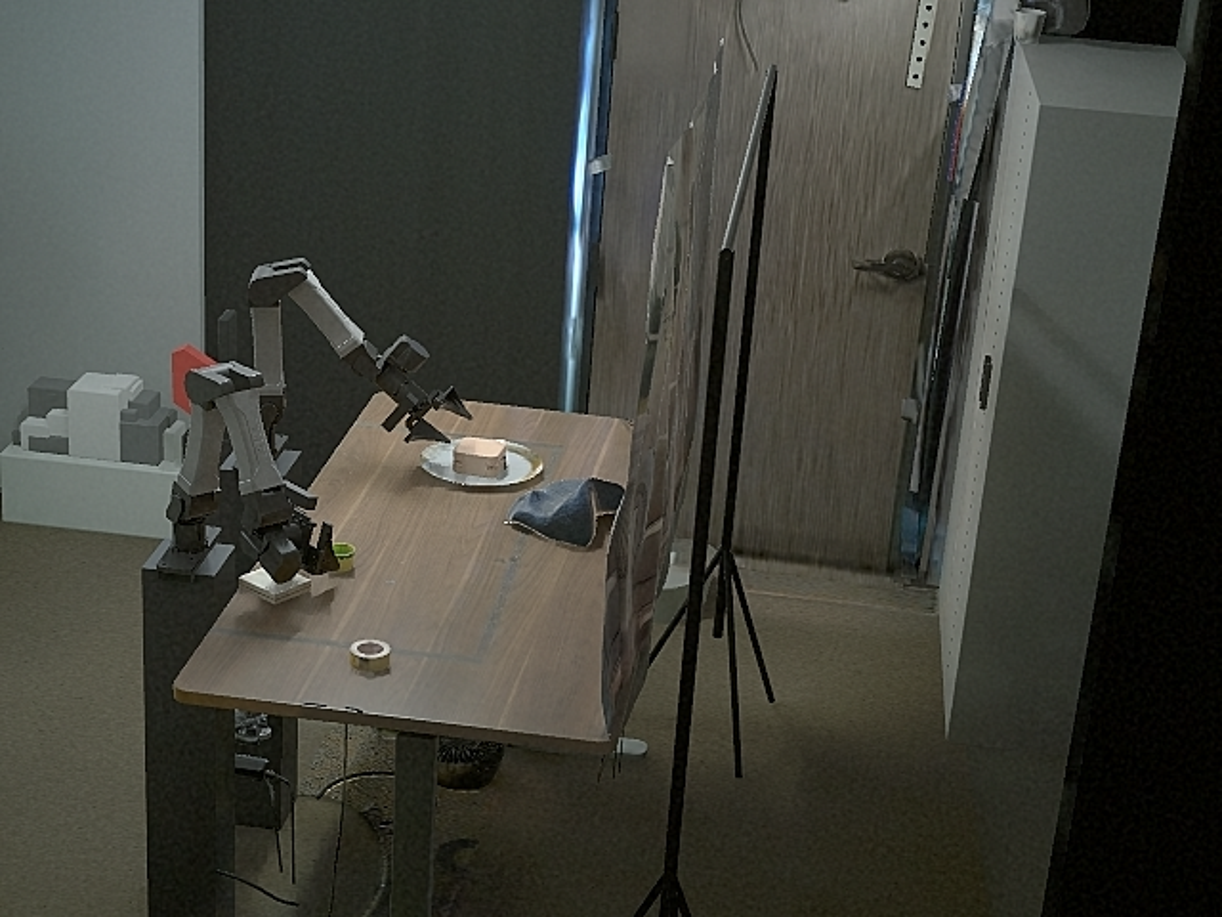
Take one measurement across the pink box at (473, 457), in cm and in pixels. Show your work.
Actual size ≈ 11.3 cm
Edge pixels: (452, 457), (505, 457)
Size in the image = 505 − 452 = 53 px
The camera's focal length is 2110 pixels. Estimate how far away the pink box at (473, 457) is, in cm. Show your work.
Distance = focal length × actual size ÷ size in the image = 2110 × 11.3 ÷ 53 = 449.9 cm
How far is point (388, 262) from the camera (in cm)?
596.8
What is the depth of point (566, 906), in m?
4.546
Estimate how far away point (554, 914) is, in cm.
451.7
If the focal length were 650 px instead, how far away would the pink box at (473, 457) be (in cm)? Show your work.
Distance = focal length × actual size ÷ size in the image = 650 × 11.3 ÷ 53 = 138.6 cm
